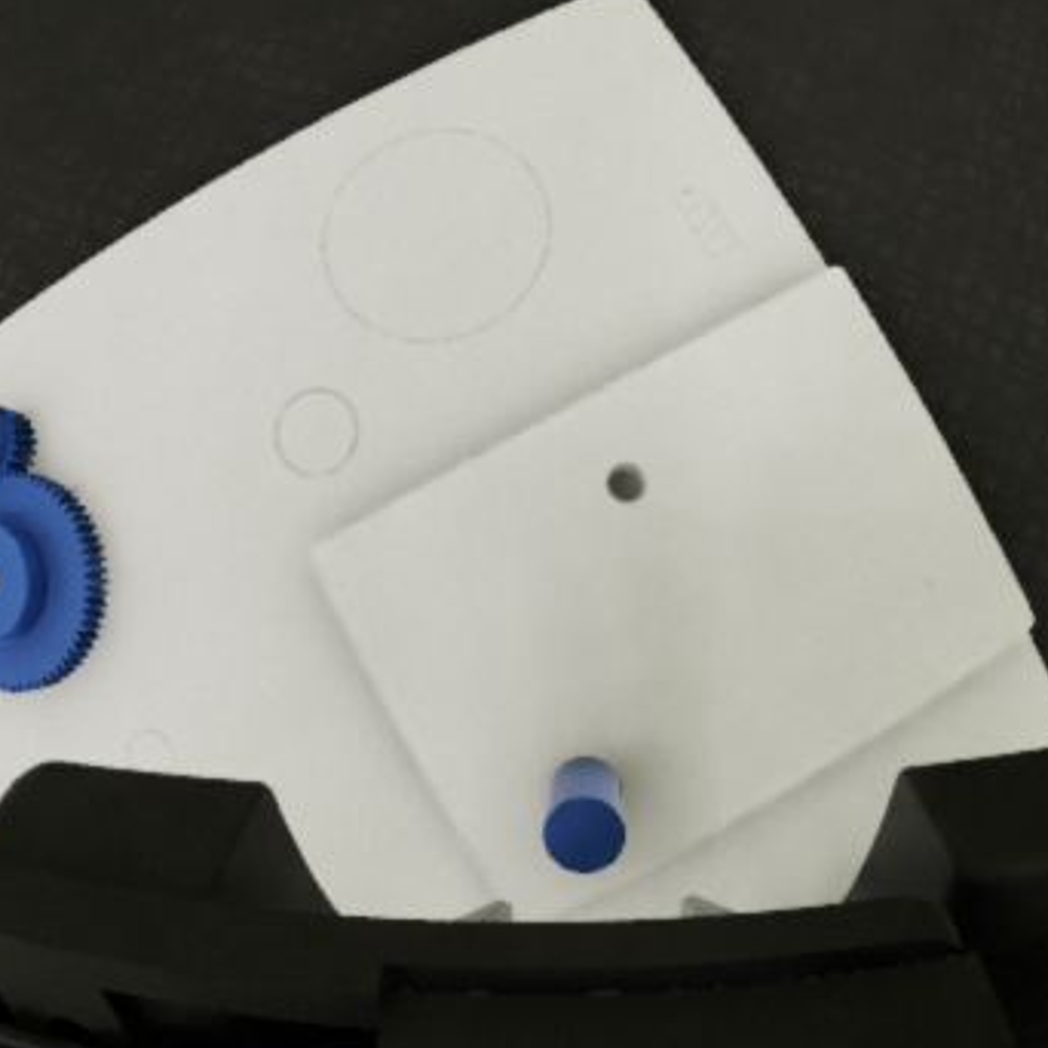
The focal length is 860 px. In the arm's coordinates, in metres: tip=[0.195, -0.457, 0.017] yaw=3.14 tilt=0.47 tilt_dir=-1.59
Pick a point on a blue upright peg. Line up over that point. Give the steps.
Blue upright peg: at (586, 838)
Spot straight below the gripper: (594, 844)
Error right in the image ≈ -0.001 m
Error up in the image ≈ 0.013 m
Image right, in the arm's axes = (cos(yaw), sin(yaw)) = (cos(3.14), sin(3.14)) = (-1.000, 0.002)
Image up, in the arm's axes = (-sin(yaw), cos(yaw)) = (-0.002, -1.000)
Move = error right · image right + error up · image up = -0.001 · (-1.000, 0.002) + 0.013 · (-0.002, -1.000) = (0.001, -0.013) m
Target = tip + move = (0.195, -0.457) + (0.001, -0.013) = (0.196, -0.470) m
Distance to move = √(0.001² + (-0.013)²) = 0.013 m
Lined up before the move (within 0.02 m)? 0.013 < 0.02, so yes
